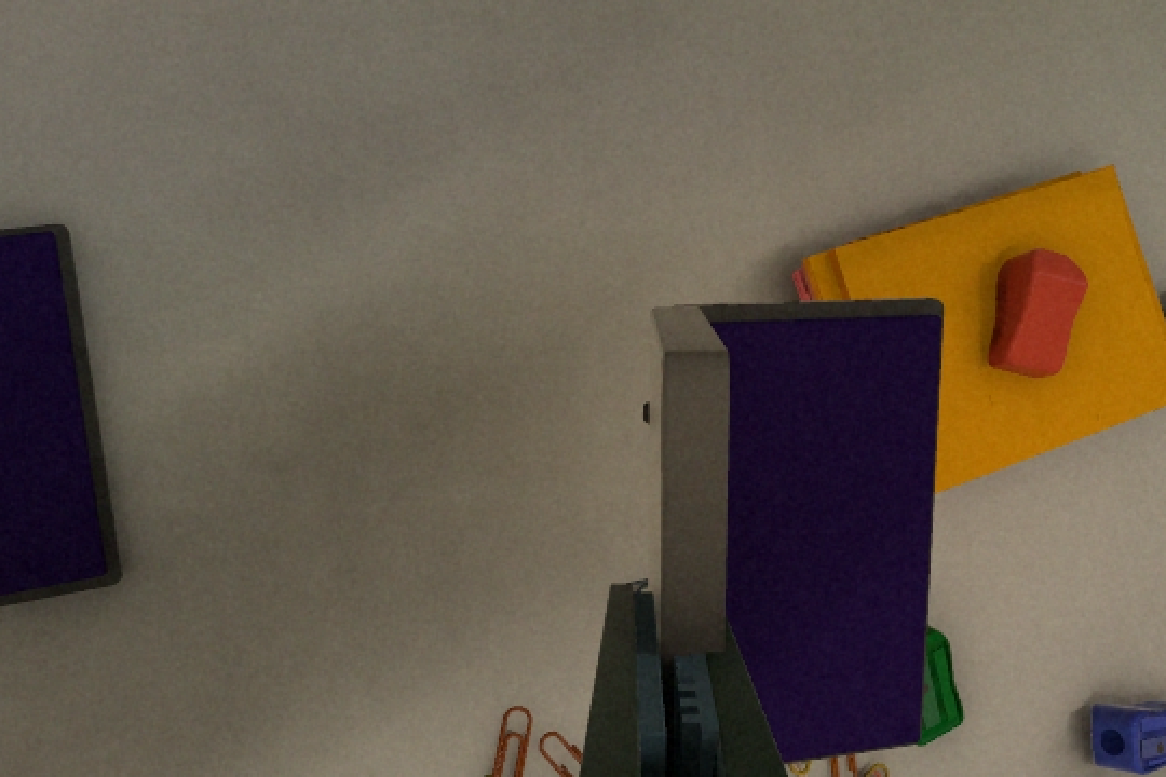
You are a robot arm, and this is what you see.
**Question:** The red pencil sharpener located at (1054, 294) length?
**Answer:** 3.7 centimetres

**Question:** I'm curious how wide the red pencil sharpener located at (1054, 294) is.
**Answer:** 2.2 centimetres

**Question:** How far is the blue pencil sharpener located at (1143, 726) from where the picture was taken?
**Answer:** 34.5 centimetres

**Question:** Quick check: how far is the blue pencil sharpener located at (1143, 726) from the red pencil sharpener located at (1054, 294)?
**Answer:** 14.0 centimetres

